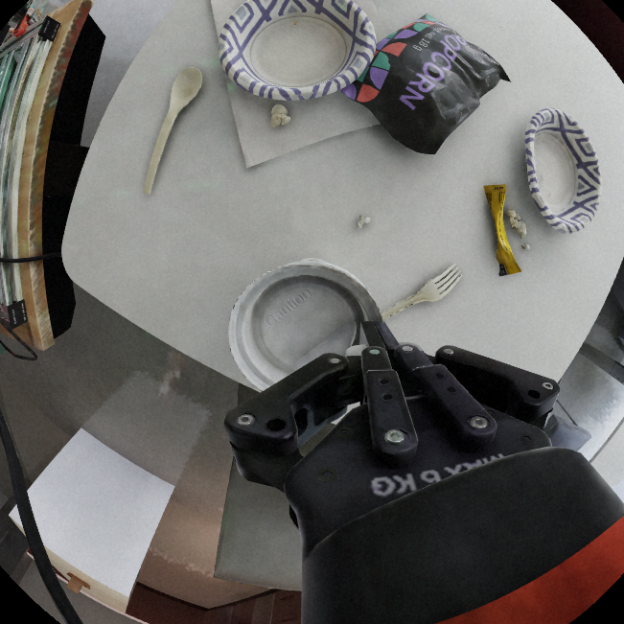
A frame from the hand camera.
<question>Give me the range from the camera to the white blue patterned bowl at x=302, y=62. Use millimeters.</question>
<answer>209 mm or so.</answer>
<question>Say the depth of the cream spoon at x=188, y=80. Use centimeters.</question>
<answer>Depth: 21.2 cm.</answer>
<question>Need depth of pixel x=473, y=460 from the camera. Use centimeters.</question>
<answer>Maybe 6.2 cm.</answer>
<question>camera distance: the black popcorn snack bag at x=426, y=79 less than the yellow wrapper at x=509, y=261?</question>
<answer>yes</answer>
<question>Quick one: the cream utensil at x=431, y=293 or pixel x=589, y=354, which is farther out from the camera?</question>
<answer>Pixel x=589, y=354 is more distant.</answer>
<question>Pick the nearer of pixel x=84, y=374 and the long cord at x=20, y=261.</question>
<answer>The closer one is the long cord at x=20, y=261.</answer>
